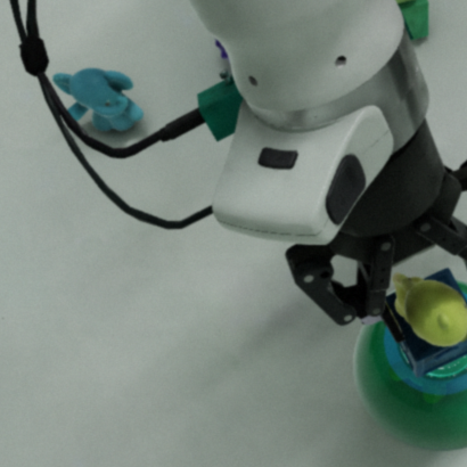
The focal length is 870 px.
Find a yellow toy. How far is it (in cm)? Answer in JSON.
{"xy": [428, 311], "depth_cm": 55.3}
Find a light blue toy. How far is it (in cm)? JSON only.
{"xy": [100, 91], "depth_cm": 79.6}
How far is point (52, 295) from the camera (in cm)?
81.4
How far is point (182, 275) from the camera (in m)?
0.810
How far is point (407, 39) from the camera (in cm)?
41.3
